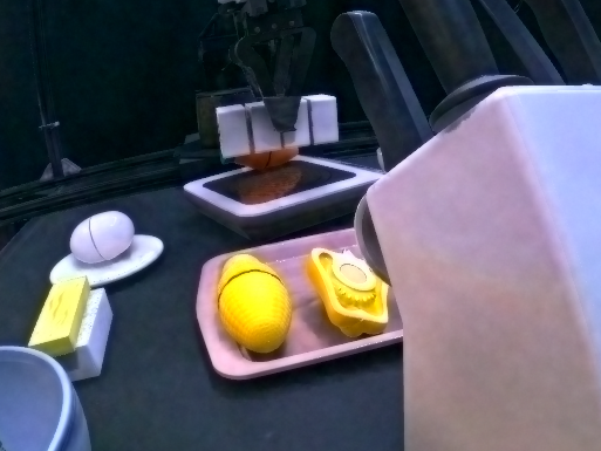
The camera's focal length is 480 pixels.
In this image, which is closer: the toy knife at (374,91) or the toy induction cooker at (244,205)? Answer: The toy knife.
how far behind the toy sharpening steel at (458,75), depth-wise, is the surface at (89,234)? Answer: 274 millimeters.
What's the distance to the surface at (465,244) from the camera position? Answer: 101 millimeters.
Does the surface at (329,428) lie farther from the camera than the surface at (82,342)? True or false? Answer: False.
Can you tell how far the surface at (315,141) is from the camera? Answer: 373 millimeters.
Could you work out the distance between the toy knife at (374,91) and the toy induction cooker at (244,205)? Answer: 255 millimeters.
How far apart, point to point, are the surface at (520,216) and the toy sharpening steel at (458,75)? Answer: 34 millimeters.
